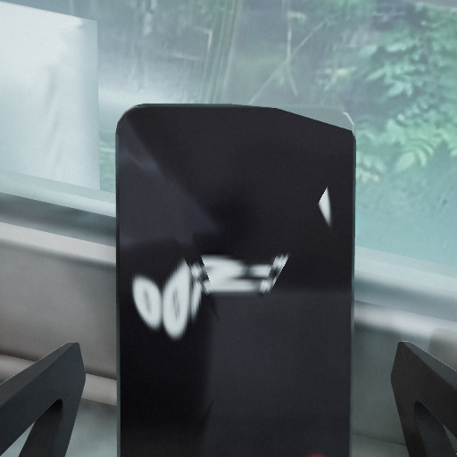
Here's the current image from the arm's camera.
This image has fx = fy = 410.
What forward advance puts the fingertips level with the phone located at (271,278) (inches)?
0.7
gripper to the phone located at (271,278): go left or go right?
right
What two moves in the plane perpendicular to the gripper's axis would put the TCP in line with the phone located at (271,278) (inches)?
right by 0.4; up by 0.6
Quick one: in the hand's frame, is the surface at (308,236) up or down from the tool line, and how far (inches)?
up by 1.0
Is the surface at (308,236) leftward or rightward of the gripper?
right
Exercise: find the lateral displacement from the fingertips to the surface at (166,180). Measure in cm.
left by 2.1
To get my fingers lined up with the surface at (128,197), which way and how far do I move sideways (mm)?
left by 32
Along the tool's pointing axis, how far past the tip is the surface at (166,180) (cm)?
2.8
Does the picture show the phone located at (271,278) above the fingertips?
yes
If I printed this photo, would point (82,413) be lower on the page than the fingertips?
yes
